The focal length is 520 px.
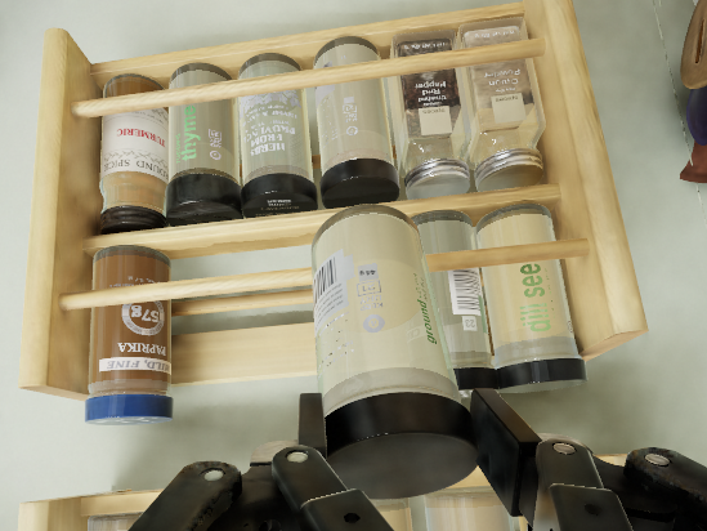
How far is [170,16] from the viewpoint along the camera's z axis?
0.470 metres

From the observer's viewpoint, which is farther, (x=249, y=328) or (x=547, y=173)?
(x=249, y=328)

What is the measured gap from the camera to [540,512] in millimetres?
105

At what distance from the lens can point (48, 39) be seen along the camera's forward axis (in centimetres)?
33.8

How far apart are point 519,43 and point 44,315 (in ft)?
1.026

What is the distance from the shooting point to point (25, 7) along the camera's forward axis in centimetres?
48.4

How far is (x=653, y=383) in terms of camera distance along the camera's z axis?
1.111ft

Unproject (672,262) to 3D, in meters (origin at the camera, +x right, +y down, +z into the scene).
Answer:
(0.216, 0.003, 0.368)

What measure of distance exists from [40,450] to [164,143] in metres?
0.233

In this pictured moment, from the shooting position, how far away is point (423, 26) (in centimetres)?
36.4

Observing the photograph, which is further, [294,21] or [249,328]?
[294,21]

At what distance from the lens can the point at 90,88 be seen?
1.195ft

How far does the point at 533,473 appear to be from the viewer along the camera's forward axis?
0.394ft

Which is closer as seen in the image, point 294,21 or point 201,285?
point 201,285

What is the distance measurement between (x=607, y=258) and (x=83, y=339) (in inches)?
11.67

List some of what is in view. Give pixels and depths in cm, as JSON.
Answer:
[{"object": "spice jar", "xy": [366, 313], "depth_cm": 17.2}, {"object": "wooden spice shelf", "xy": [58, 358], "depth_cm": 27.4}]

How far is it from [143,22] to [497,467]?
476 mm

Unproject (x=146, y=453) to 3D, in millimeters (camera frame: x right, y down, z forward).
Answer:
(-145, 132, 336)
